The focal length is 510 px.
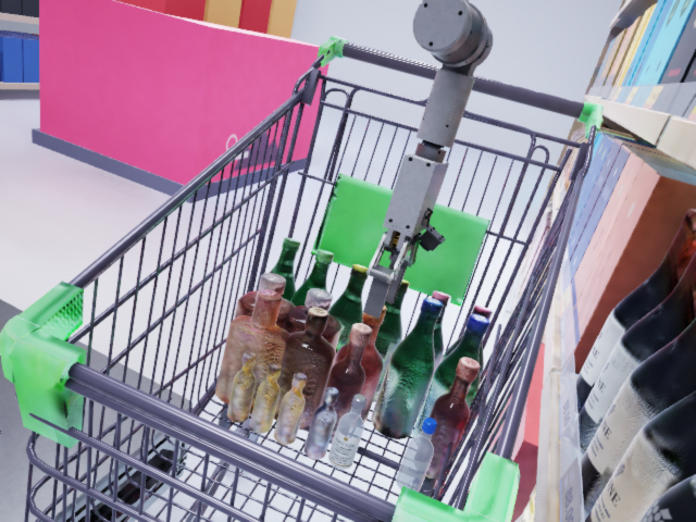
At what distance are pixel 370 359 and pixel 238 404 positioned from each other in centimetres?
18.8

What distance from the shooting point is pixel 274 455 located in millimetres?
305

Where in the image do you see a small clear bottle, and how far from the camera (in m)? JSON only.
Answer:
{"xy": [345, 448], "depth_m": 0.640}

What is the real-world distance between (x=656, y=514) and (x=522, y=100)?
710 millimetres

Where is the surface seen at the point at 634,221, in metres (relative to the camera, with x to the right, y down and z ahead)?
(0.401, -0.056, 0.713)

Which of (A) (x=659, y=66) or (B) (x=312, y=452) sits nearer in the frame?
(B) (x=312, y=452)

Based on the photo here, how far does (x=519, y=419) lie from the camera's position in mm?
362

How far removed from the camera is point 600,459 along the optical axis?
1.741ft

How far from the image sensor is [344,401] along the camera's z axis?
0.67 meters

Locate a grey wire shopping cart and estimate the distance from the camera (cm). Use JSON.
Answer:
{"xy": [25, 339], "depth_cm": 33.7}

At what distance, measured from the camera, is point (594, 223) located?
1.03 meters

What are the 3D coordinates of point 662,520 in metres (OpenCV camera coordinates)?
(0.211, 0.174, 0.341)

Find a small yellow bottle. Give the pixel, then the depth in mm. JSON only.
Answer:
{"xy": [285, 426], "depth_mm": 659}

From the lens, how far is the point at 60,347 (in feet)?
1.11

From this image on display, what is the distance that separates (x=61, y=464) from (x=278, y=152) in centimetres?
56.7

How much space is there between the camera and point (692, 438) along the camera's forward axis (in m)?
0.39

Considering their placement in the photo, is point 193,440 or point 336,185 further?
point 336,185

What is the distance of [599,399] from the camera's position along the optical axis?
2.000ft

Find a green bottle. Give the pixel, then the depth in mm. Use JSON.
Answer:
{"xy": [396, 409], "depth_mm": 726}

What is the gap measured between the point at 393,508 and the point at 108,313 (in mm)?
313

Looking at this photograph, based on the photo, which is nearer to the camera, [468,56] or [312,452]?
[468,56]
